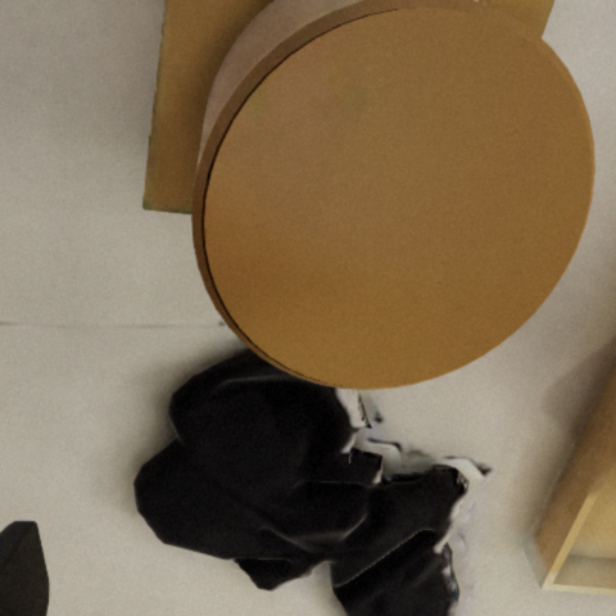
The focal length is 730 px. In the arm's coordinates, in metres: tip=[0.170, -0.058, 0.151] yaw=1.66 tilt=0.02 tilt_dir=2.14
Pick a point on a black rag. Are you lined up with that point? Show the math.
Black rag: pixel (240, 494)
Going straight down, the gripper lands at: (324, 312)
Error right in the image ≈ -0.018 m
Error up in the image ≈ -0.133 m
Image right, in the arm's axes = (cos(yaw), sin(yaw)) = (cos(1.66), sin(1.66)) = (-0.089, 0.996)
Image up, in the arm's axes = (-sin(yaw), cos(yaw)) = (-0.996, -0.089)
Move = error right × image right + error up × image up = -0.018 × (-0.089, 0.996) + (-0.133) × (-0.996, -0.089) = (0.134, -0.006) m
New position = tip + move = (0.170, -0.058) + (0.134, -0.006) = (0.304, -0.064) m
Length of the move = √(0.134² + (-0.006)²) = 0.134 m
Lined up (within 0.02 m)? 0.134 ≥ 0.02, so no
